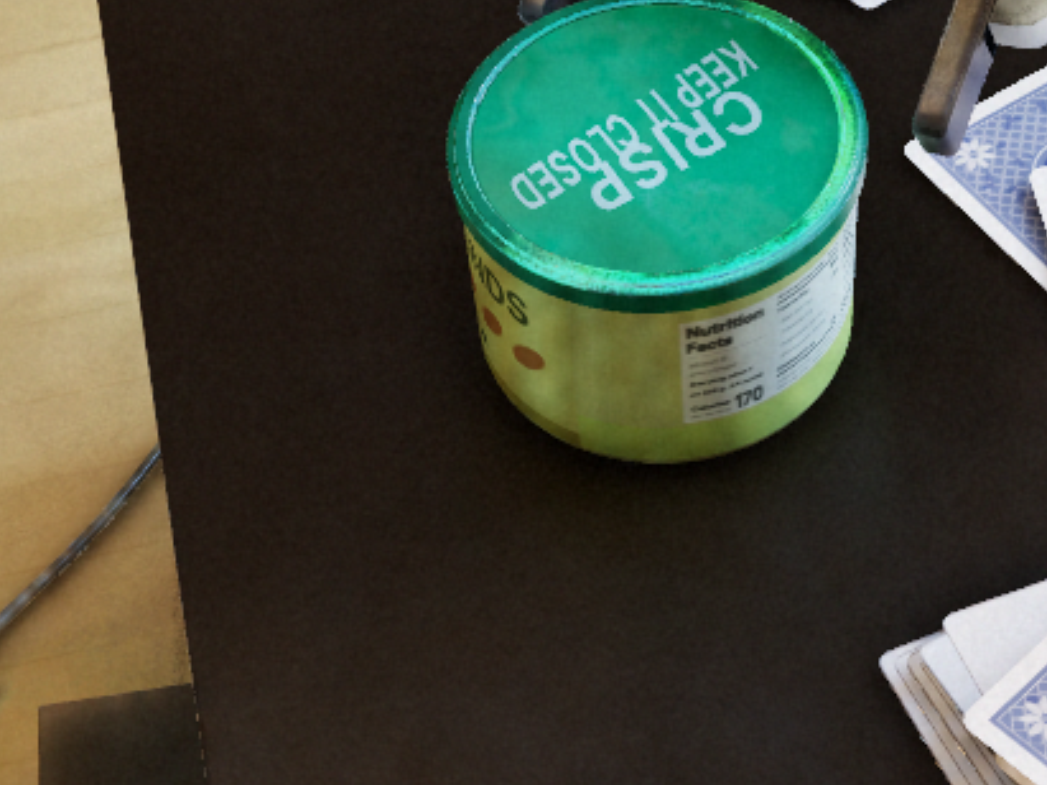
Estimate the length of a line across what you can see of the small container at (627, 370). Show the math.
Physical size ≈ 8.0 cm
Opposite edges: (484, 348), (850, 329)
Size in the image = √((850 − 484)² + (348 − 329)²) = 366 px
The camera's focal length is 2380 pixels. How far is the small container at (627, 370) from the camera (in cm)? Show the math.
Distance = focal length × physical size / size in the image = 2380 × 8.0 / 366 = 52.0 cm
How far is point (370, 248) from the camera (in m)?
0.572
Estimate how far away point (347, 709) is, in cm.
49.4
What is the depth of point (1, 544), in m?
1.441
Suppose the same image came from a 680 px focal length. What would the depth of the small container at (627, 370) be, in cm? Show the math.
Distance = focal length × physical size / size in the image = 680 × 8.0 / 366 = 14.9 cm
